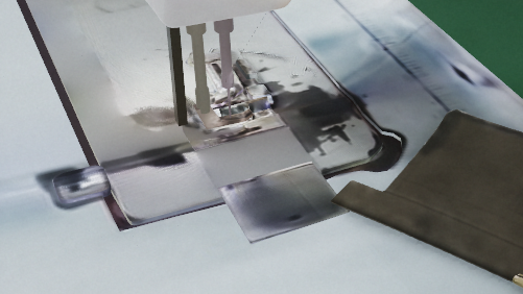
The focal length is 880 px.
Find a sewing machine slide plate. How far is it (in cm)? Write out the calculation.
Location: (268, 199)
Endpoints: (233, 216), (329, 185)
Size in the image = sqrt((329 - 233)**2 + (216 - 185)**2) = 101 px
Actual size ~ 6.4 cm
Depth = focal length * actual size / size in the image = 880 * 6.4 / 101 = 55.8 cm
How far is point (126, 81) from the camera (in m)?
0.629
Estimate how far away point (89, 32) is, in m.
0.683
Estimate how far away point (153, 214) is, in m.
0.518
